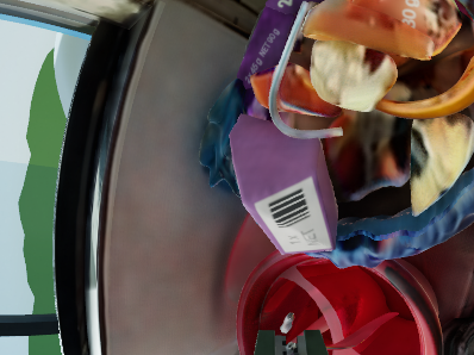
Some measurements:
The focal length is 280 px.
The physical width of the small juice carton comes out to 1.6 in.
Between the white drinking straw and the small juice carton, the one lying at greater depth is the white drinking straw.
